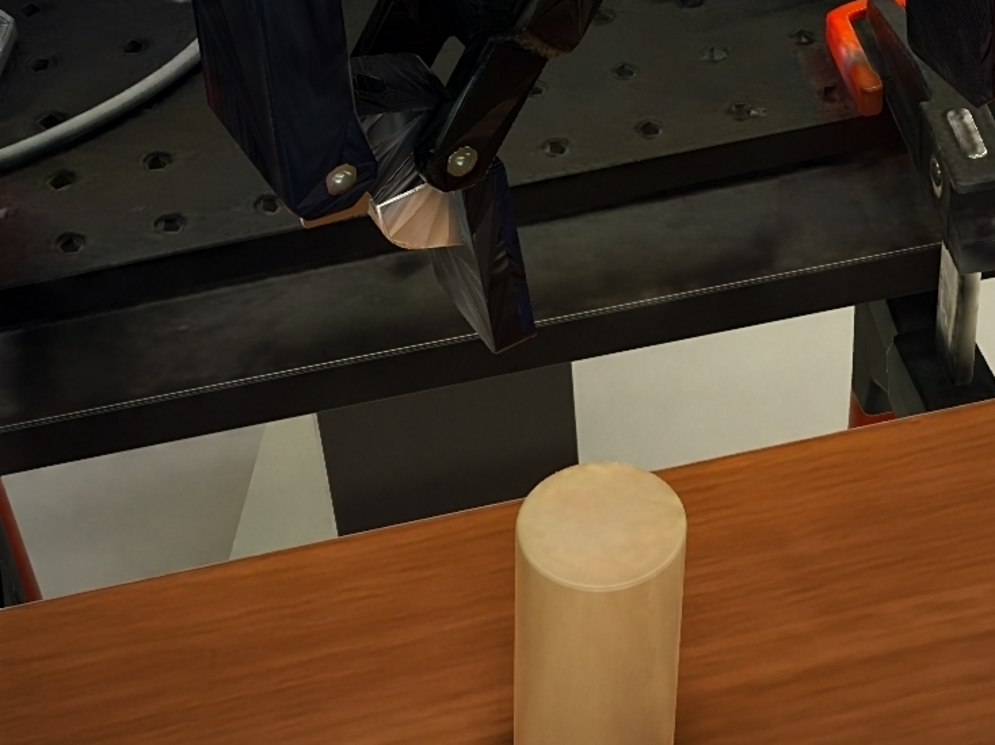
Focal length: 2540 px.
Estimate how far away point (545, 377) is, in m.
0.772
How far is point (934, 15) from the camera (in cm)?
41.5
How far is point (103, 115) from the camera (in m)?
0.671
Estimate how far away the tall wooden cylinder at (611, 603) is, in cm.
47.4
